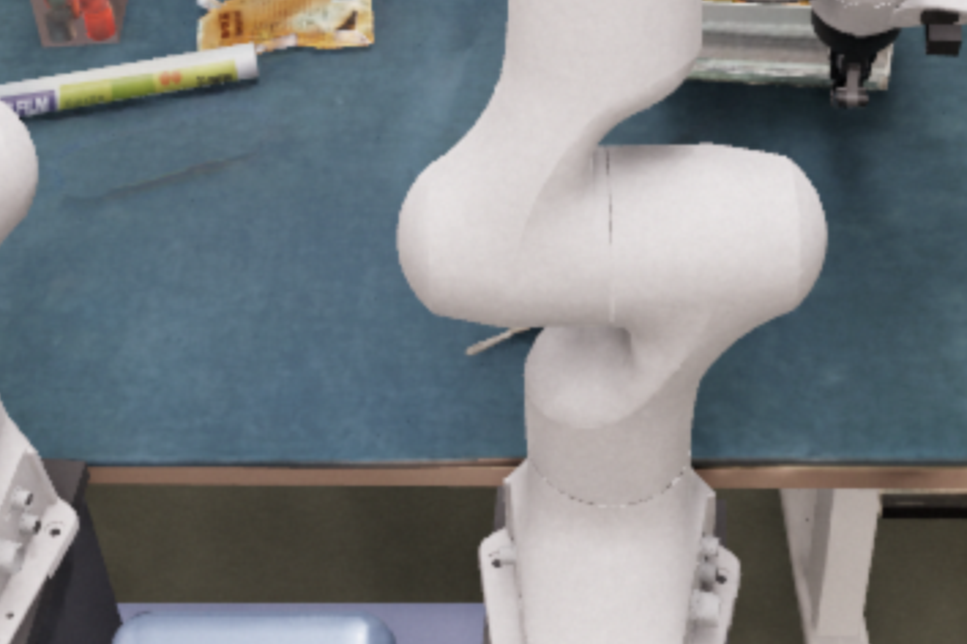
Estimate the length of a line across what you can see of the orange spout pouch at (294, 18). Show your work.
True size ≈ 18.4 cm
Opposite edges: (199, 27), (371, 11)
Size in the image = √((371 − 199)² + (27 − 11)²) = 173 px
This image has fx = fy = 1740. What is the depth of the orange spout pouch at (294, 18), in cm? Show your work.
Distance = focal length × true size / size in the image = 1740 × 18.4 / 173 = 185.1 cm
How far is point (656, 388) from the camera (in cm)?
106.7
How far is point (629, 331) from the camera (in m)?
1.062
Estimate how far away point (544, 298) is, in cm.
102.5
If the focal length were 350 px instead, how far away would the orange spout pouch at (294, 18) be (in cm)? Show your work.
Distance = focal length × true size / size in the image = 350 × 18.4 / 173 = 37.2 cm
